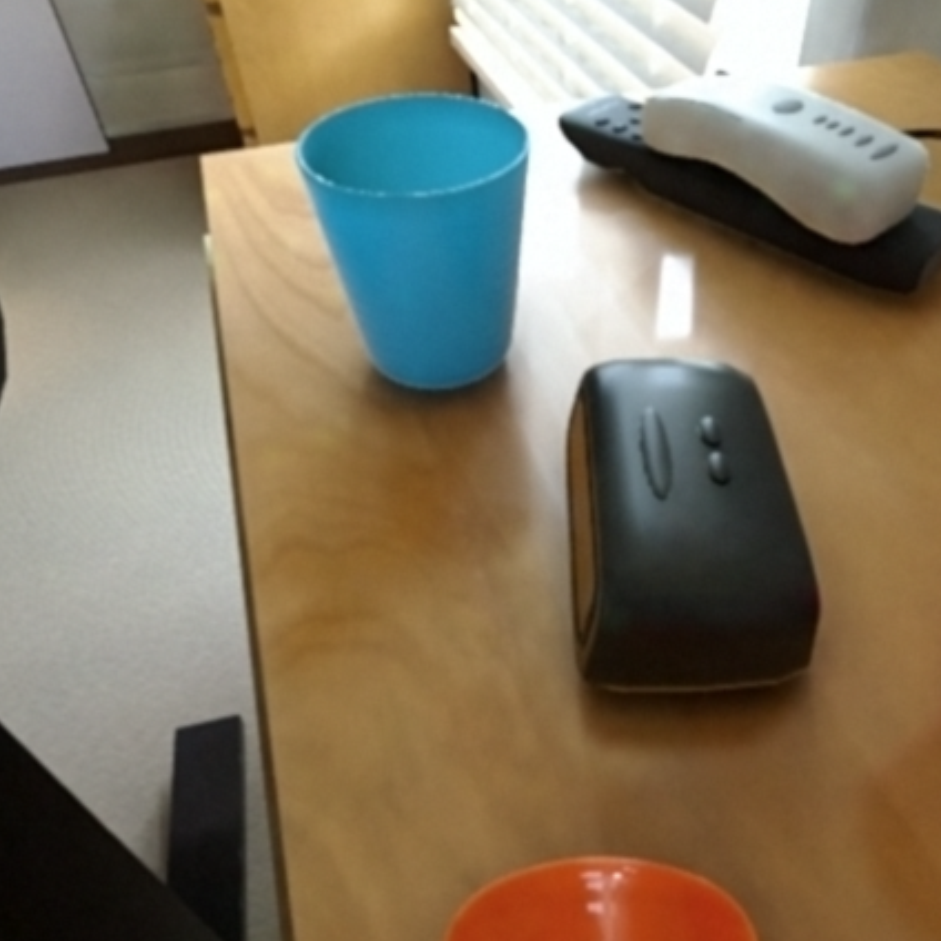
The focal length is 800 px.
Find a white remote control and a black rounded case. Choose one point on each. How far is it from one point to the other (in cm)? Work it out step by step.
White remote control: at (731, 129), depth: about 33.9 cm
Black rounded case: at (731, 551), depth: about 19.8 cm
Offset across the image: about 17.1 cm
Depth offset = 33.9 - 19.8 = 14.1 cm
Distance = sqrt(offset across the image^2 + depth offset^2) = sqrt(17.1^2 + 14.1^2) = 22.2 cm
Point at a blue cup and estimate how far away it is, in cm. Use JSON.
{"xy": [396, 203], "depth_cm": 23.3}
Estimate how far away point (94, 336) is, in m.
1.648
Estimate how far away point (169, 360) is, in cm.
158.4
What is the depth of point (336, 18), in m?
1.543
